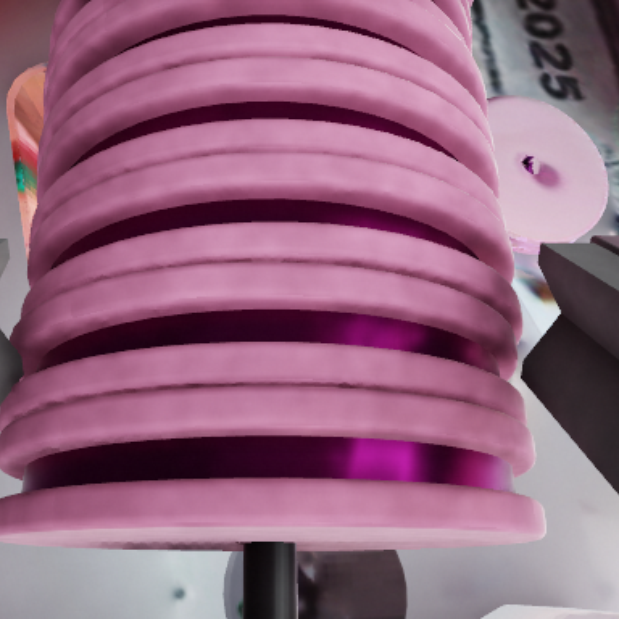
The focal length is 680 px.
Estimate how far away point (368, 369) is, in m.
0.08
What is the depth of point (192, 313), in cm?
8.8
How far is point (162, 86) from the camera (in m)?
0.10
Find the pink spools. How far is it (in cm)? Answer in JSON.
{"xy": [284, 292], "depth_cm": 8.3}
